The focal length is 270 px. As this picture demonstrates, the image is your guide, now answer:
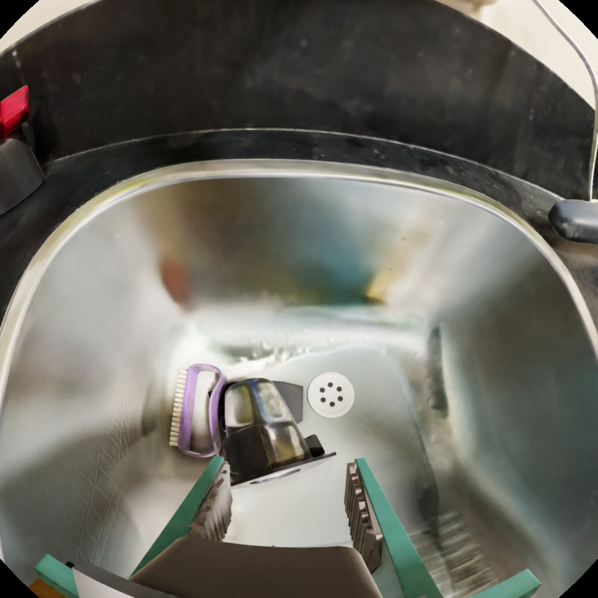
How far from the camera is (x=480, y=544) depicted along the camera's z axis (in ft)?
0.46

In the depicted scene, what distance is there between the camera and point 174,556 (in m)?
0.02

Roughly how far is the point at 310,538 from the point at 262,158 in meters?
0.32

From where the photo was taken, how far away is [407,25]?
124mm

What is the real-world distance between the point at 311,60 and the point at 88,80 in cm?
19.7

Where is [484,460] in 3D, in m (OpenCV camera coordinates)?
(0.213, 0.186, 0.224)

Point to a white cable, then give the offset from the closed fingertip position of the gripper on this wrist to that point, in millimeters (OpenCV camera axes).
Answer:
(588, 199), offset (313, -184, 61)

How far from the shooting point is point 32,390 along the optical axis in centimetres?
10.1

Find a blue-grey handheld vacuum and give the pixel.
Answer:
(575,228)

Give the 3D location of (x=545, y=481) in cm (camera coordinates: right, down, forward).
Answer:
(23.4, 17.4, 13.9)

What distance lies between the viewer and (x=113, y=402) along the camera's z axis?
0.20 meters

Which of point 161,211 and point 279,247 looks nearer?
point 161,211

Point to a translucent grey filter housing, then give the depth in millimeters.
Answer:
(256, 438), 191 millimeters

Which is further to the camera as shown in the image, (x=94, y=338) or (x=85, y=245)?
(x=94, y=338)

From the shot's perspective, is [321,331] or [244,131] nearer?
[244,131]

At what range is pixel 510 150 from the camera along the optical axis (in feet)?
0.70

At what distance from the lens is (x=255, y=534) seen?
0.18m

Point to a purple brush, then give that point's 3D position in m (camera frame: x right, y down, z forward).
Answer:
(185, 411), at (-0.115, 0.115, 0.245)

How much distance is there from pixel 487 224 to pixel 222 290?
27.2 cm

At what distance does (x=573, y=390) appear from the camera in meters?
0.14

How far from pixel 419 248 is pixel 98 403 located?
0.32 metres
